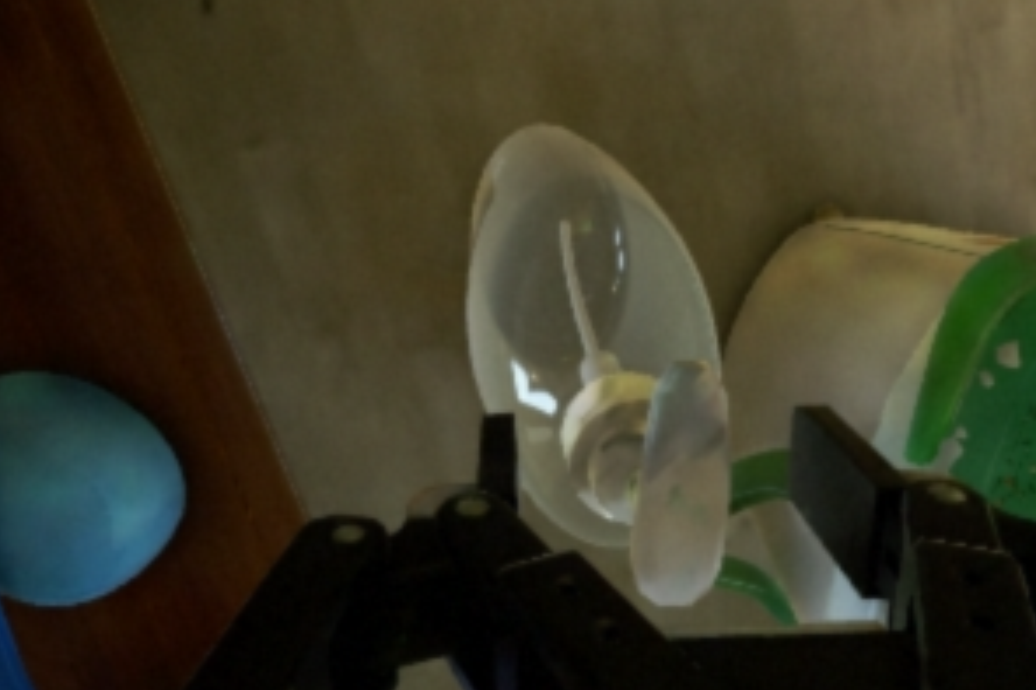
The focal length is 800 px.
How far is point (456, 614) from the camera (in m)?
0.120
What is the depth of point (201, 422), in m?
0.234
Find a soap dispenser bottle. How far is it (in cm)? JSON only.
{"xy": [582, 401], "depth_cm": 17.5}
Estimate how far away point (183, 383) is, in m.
0.231
